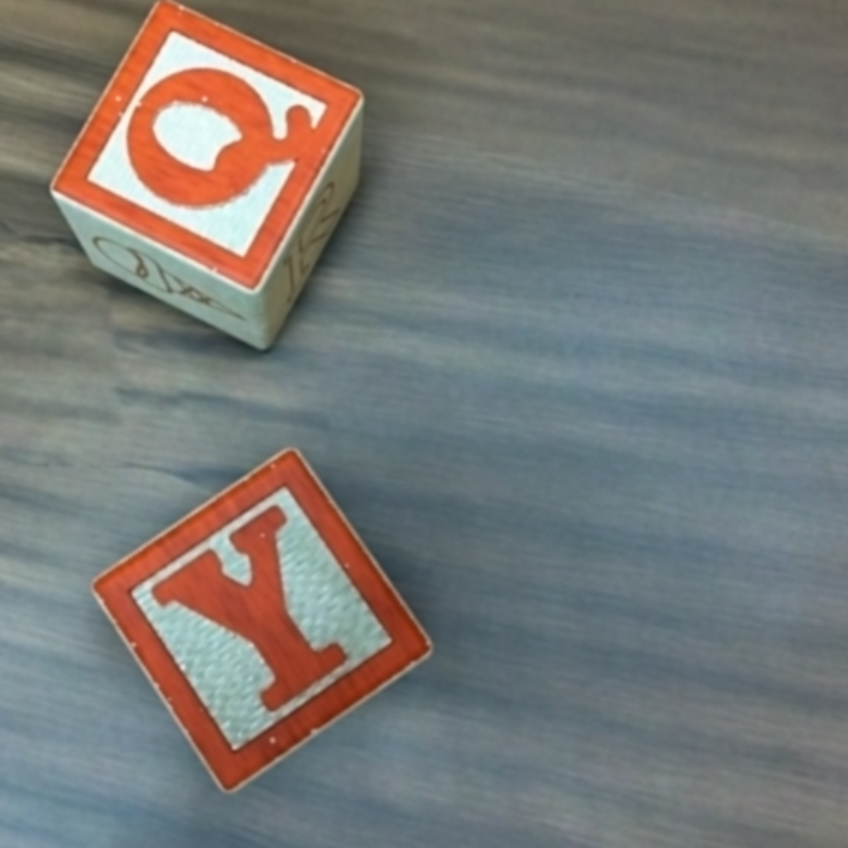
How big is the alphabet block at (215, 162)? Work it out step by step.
True span: about 3.8 cm
Endpoints: (148, 293), (273, 50)
Apparent span = sqrt((273 - 148)^2 + (293 - 50)^2) = 273 px
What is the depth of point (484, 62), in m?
0.189
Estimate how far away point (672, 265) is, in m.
0.183
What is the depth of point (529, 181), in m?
0.186
